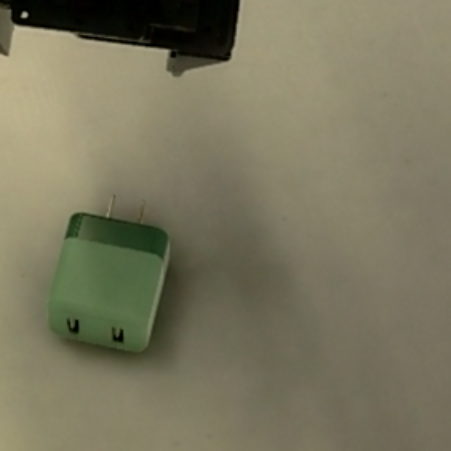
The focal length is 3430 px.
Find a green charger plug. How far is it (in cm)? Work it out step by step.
Pixel: (91, 272)
Endpoints: (92, 341), (122, 220)
Size in pixels = √((122 − 92)² + (341 − 220)²) = 125 px
Actual size ≈ 5.0 cm
Depth = focal length × actual size / size in pixels = 3430 × 5.0 / 125 = 137.2 cm
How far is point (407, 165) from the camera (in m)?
1.418
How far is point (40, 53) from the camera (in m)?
1.457
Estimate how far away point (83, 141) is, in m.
1.432
